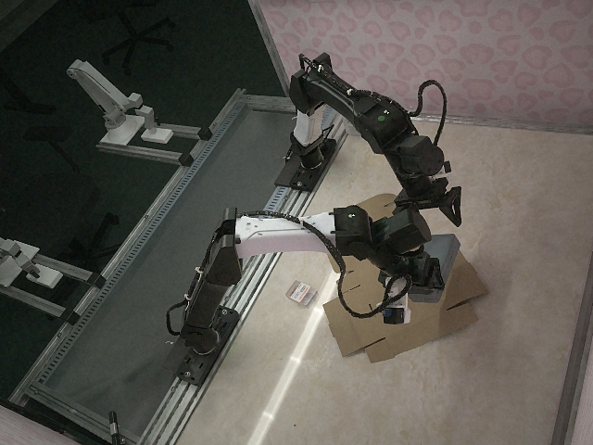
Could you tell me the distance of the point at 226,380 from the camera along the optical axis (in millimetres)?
1223

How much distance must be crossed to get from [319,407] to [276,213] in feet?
1.459

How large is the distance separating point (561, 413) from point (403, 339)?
32.3cm

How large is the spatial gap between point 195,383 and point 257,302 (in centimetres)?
24.4

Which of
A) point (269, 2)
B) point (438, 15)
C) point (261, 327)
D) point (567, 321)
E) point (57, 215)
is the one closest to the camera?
point (567, 321)

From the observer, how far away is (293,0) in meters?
1.535

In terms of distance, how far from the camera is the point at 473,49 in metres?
1.399

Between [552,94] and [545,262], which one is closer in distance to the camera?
[545,262]

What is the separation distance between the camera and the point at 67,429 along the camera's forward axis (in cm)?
218.3

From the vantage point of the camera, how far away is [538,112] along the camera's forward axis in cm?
145.6

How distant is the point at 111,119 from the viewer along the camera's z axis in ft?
6.056

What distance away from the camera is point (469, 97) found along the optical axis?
152.7 cm

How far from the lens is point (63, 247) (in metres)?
2.230

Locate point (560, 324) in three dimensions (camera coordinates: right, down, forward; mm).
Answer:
(533, 207, 1064)

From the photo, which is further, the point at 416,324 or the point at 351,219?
the point at 416,324

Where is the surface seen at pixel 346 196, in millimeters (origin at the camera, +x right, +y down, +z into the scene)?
(138, -73, 1464)

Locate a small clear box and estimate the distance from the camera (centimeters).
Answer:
(297, 293), 128.6 centimeters

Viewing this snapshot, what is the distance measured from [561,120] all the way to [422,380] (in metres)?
0.843
